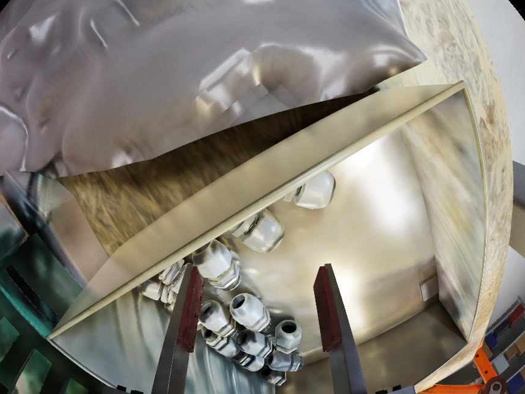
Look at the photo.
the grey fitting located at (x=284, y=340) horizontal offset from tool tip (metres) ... 0.03 right
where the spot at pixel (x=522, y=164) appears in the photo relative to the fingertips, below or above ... above
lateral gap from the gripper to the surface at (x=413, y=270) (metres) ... 0.18 right
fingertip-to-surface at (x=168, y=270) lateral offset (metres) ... 0.08 left
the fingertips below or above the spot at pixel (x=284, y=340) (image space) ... above
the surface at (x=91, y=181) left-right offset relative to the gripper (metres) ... 0.17 left
